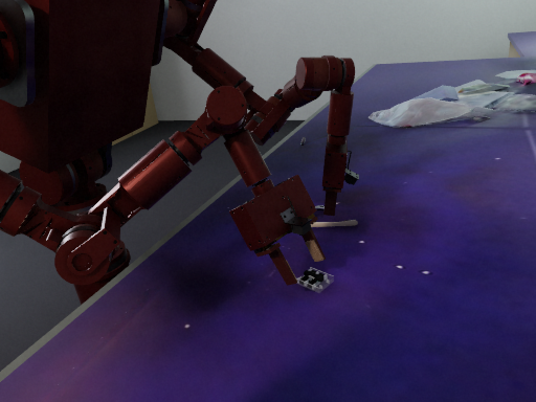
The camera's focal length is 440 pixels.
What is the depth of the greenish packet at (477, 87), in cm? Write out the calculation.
Real size ≈ 16.4 cm
Opposite edges: (458, 91), (499, 84)
Size in the image = √((499 − 458)² + (91 − 84)²) = 42 px
Depth = focal length × real size / size in the image = 440 × 16.4 / 42 = 171.8 cm
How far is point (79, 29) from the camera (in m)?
0.69
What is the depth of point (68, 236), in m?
0.57
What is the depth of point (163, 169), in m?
0.66
